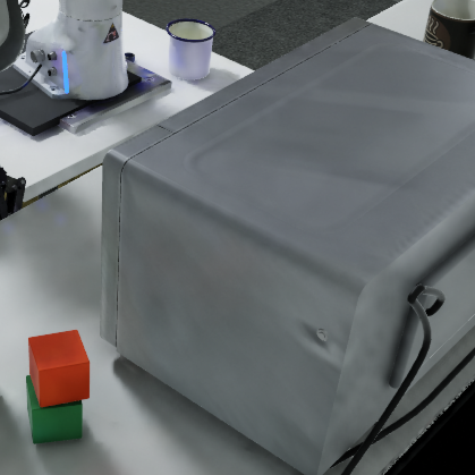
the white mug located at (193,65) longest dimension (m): 0.119
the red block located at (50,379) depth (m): 0.940
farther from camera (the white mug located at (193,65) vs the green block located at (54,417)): white mug
